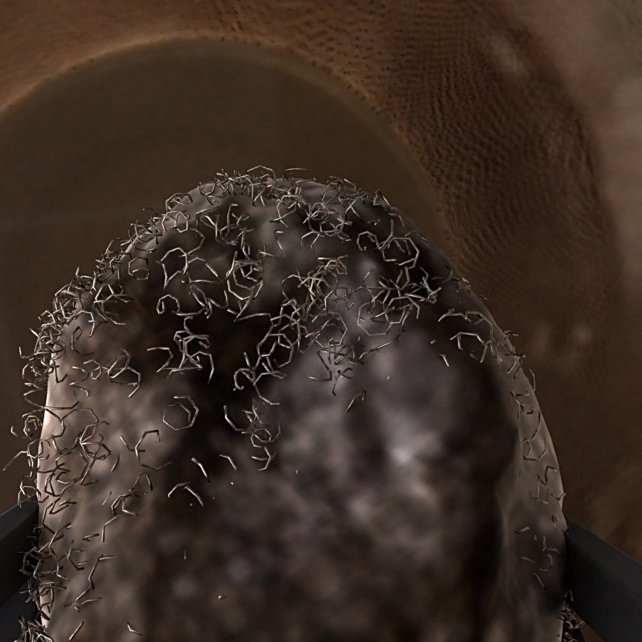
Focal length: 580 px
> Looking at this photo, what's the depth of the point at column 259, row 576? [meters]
The depth is 0.062 m.
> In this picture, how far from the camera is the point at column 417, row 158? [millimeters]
I'd say 191 mm.
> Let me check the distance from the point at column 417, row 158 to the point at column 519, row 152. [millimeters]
About 38 mm apart.
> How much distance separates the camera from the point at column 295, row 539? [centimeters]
The point at column 295, row 539 sits about 6.7 cm away.
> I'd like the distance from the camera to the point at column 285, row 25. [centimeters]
I'd say 16.6 cm.
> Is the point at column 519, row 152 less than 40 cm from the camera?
yes
